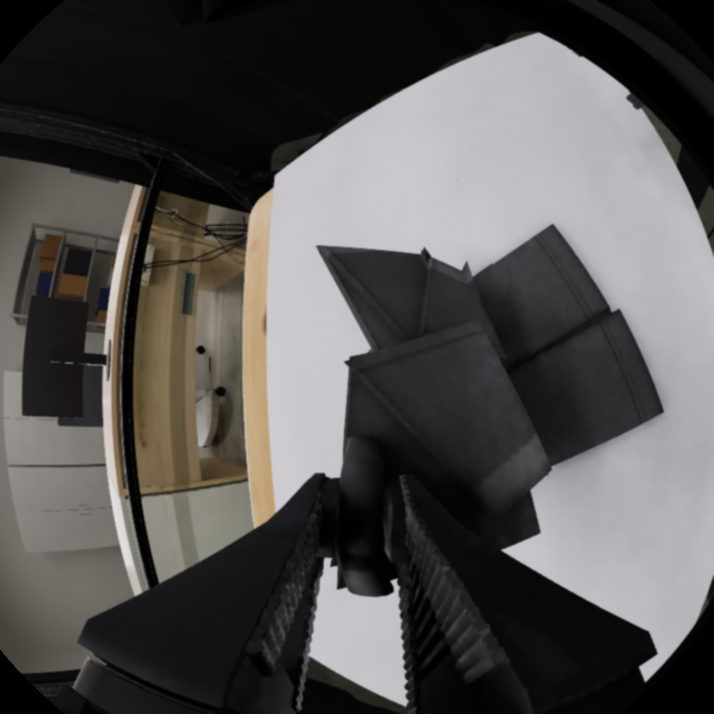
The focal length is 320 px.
Estimate the true distance between the surface at <429, 249> and the surface at <573, 445>. Use inches.
Answer:
Approximately 8.1 inches
Give me the depth of the surface at <169, 203>. Use inches.
Answer:
Approximately 51.9 inches
Could you check if the surface at <273, 385> is closer to the camera than 35 inches? Return a boolean.
Answer:
True
I want to know how far the surface at <616, 340> is from the camera. Use inches.
Answer:
Approximately 6.4 inches
How far from the camera would you say the surface at <573, 445> is, in inches?
Answer:
Approximately 7.0 inches
